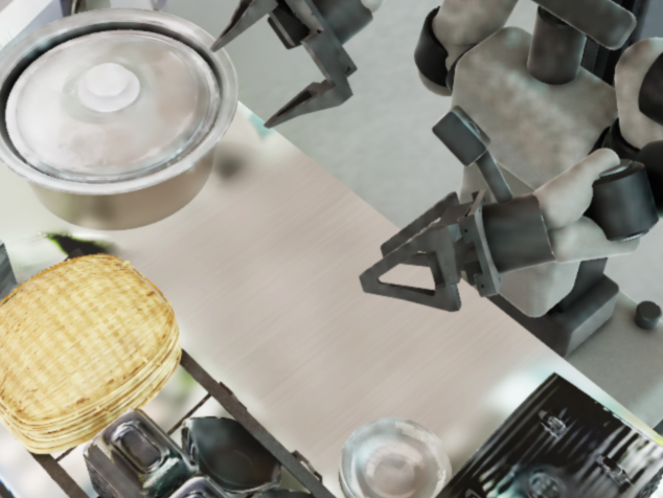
* **camera range to the black rectangular tray seen at (583, 490):** 1059 millimetres
* **the black wire rack seen at (249, 421) depth from viewpoint:** 1140 millimetres
* **the tan wicker basket seen at (87, 395) distance to camera:** 1075 millimetres
